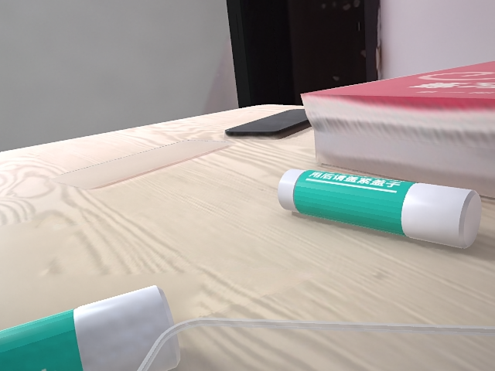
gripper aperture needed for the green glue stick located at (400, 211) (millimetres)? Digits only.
24

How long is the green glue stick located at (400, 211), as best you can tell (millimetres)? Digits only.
71

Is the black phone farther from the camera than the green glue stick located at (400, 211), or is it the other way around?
black phone

